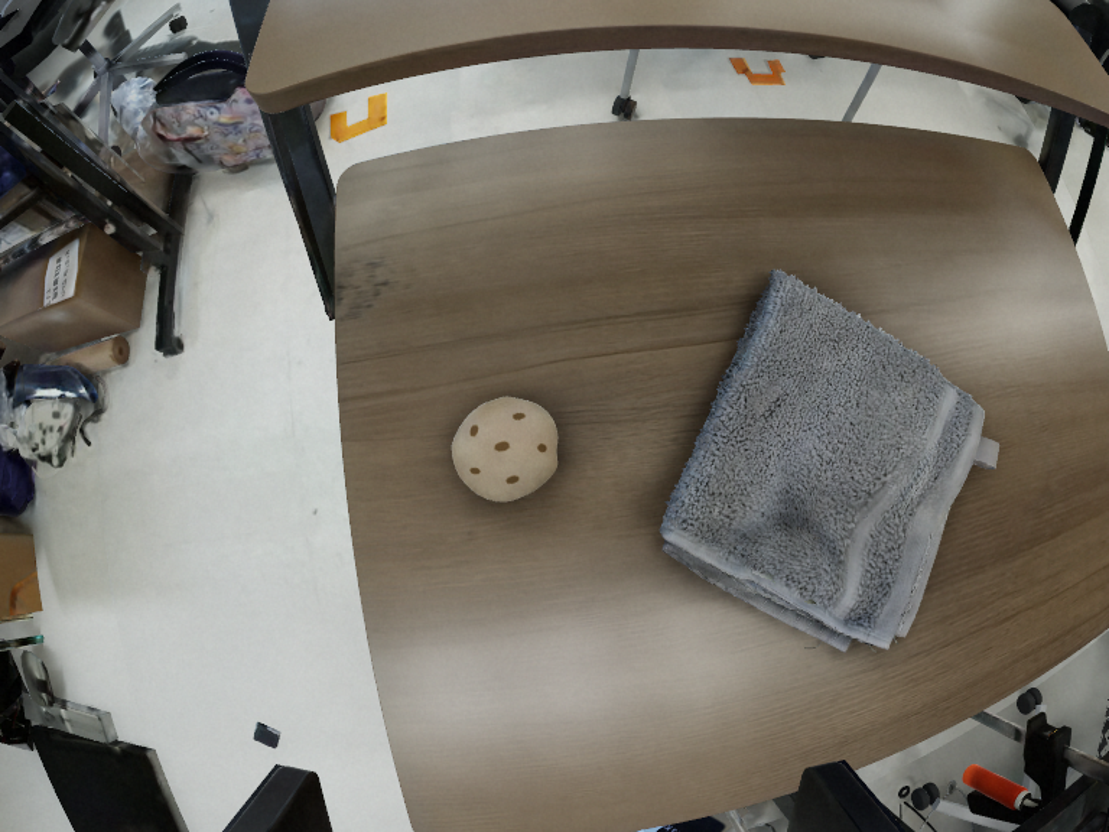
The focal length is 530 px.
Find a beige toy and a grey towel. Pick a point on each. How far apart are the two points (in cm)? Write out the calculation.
Beige toy: at (523, 454), depth: about 25.1 cm
Grey towel: at (851, 448), depth: about 25.6 cm
Offset across the image: about 17.5 cm
Depth offset = 25.6 - 25.1 = 0.5 cm
Straight-line distance = sqrt(offset across the image^2 + depth offset^2) = sqrt(17.5^2 + 0.5^2) = 17.5 cm
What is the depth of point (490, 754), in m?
0.26
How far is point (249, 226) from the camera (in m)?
1.09
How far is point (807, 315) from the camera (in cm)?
26.8
